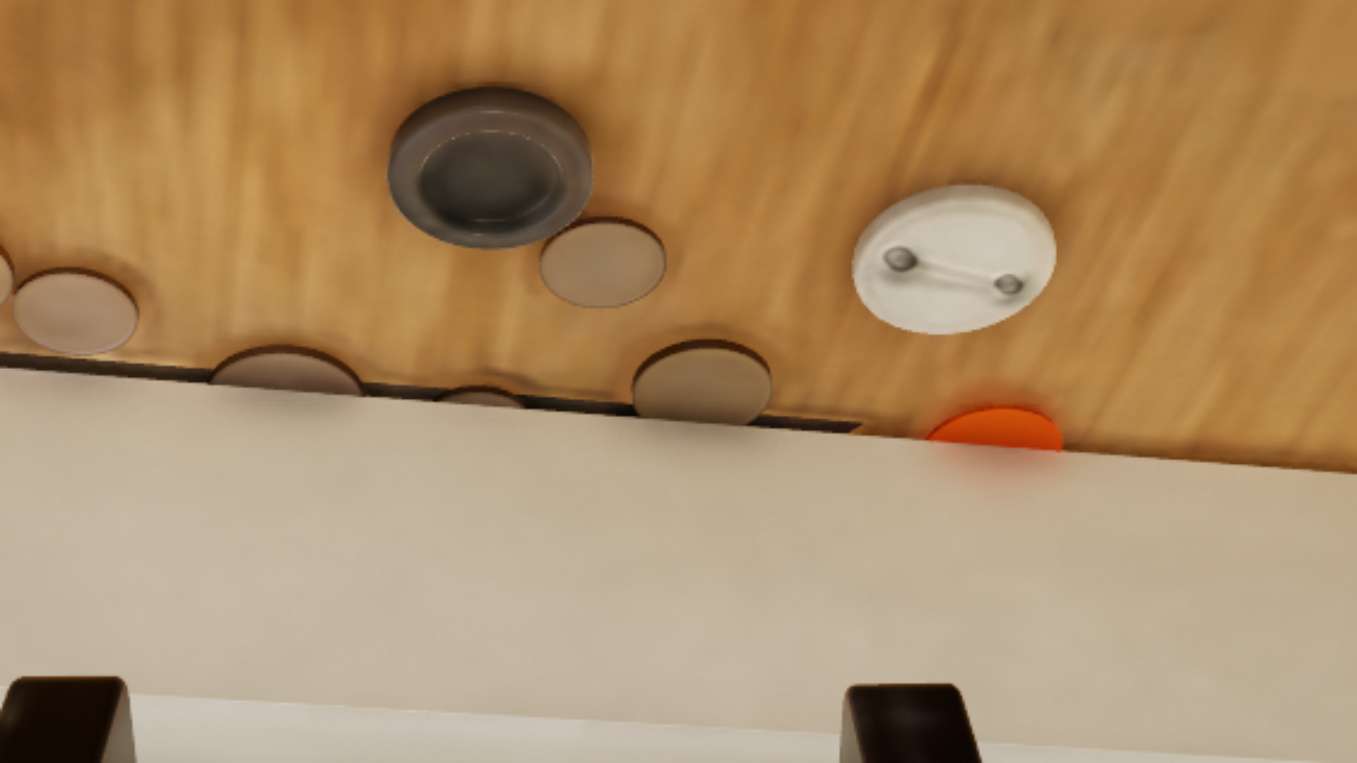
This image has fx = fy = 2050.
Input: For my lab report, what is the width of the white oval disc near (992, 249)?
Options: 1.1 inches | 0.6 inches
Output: 1.1 inches
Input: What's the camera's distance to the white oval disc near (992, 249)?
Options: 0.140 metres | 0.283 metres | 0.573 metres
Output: 0.283 metres
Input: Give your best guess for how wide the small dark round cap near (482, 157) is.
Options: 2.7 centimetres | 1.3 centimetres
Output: 2.7 centimetres
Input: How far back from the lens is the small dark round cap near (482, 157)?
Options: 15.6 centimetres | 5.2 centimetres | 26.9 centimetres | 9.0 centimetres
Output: 26.9 centimetres
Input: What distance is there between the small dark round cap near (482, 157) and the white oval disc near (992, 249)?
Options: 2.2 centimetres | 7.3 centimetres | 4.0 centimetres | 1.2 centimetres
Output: 7.3 centimetres
